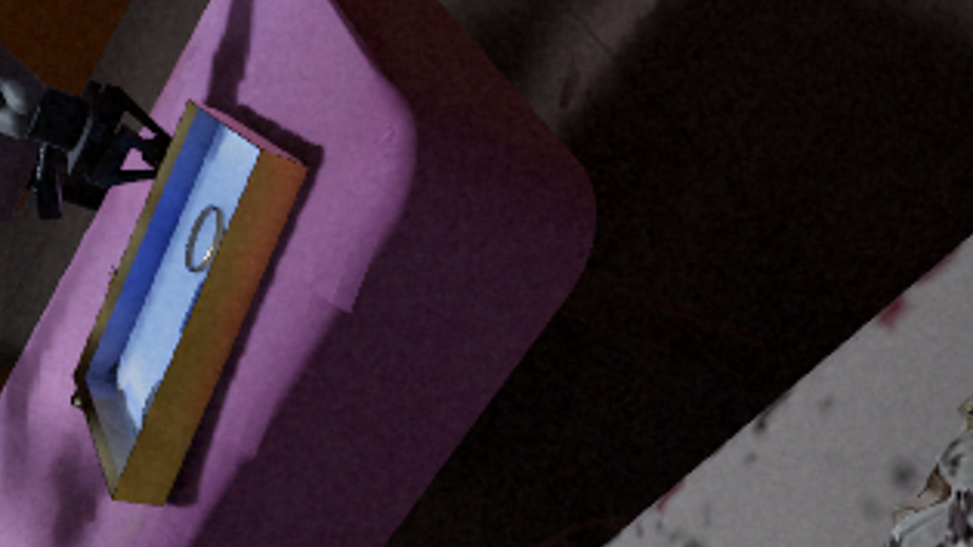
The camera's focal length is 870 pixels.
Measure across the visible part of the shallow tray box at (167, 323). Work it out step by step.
Physical size ≈ 33.0 cm
Opposite edges: (102, 475), (250, 130)
Size in the image = sqrt((250 - 102)^2 + (475 - 130)^2) = 375 px
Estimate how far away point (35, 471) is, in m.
1.029
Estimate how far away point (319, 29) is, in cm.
77.9
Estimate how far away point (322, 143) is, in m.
0.702
